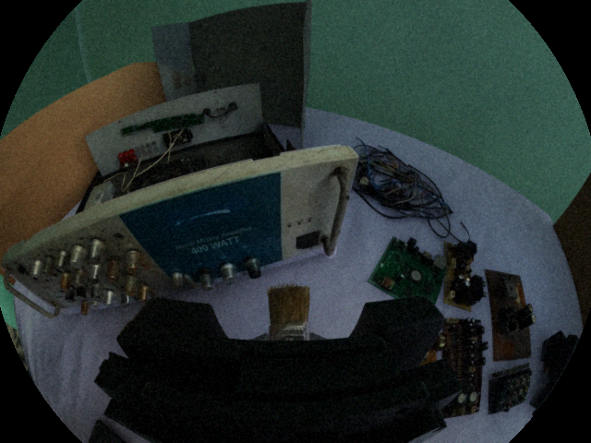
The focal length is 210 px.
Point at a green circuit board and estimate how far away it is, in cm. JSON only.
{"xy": [394, 268], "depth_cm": 25.8}
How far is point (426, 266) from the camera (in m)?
0.259
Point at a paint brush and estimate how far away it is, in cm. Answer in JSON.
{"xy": [294, 318], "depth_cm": 14.6}
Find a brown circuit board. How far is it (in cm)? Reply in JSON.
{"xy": [504, 333], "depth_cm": 16.7}
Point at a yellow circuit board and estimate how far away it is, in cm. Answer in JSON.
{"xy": [457, 270], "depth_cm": 24.6}
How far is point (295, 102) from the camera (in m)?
0.485
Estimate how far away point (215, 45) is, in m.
0.423
